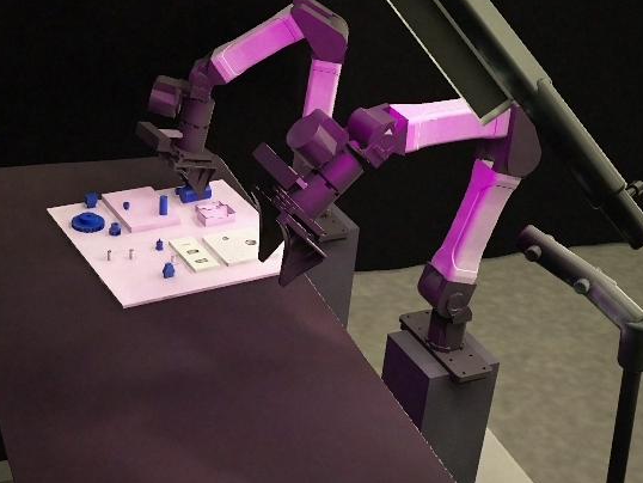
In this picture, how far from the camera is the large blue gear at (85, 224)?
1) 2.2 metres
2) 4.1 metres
1

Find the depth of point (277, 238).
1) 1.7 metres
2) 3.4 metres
1

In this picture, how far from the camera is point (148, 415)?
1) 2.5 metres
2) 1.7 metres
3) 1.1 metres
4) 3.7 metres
2

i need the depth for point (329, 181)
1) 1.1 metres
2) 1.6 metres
2

